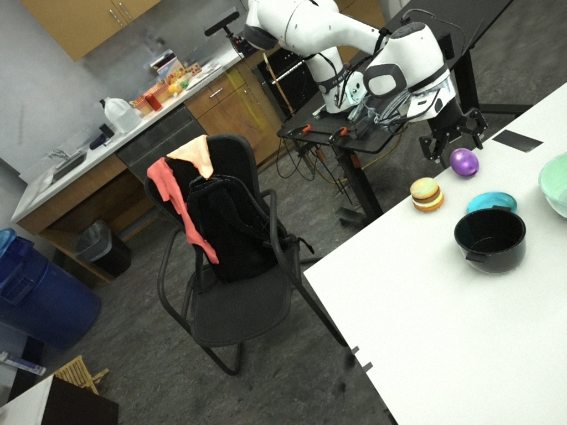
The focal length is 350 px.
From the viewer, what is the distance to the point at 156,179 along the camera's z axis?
152.0cm

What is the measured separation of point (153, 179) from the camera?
1524 mm

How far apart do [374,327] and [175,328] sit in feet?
5.857

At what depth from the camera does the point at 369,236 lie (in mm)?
913

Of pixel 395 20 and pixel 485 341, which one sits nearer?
pixel 485 341

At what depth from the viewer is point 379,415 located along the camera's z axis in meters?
1.342

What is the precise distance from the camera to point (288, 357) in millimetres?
1697

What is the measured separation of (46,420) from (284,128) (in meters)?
1.705

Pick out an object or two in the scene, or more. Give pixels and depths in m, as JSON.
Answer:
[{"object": "purple fruit", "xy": [459, 159], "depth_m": 0.861}, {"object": "black backpack", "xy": [236, 236], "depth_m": 1.459}, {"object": "black pot", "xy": [497, 237], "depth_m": 0.737}, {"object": "red shirt", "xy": [162, 184], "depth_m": 1.516}, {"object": "black chair", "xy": [246, 319], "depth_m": 1.400}]

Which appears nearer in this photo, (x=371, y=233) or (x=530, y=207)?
(x=530, y=207)

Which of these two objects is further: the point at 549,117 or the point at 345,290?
the point at 549,117

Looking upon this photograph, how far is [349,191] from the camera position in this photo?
2.305 metres

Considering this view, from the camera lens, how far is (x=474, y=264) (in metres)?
0.693

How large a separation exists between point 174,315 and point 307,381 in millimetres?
655

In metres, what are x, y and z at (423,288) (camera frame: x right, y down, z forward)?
(0.295, 0.161, 0.744)

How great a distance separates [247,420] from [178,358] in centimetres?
64.2

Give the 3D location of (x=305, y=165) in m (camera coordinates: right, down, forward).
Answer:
(0.175, -0.366, 2.757)

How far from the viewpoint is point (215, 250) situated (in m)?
1.518
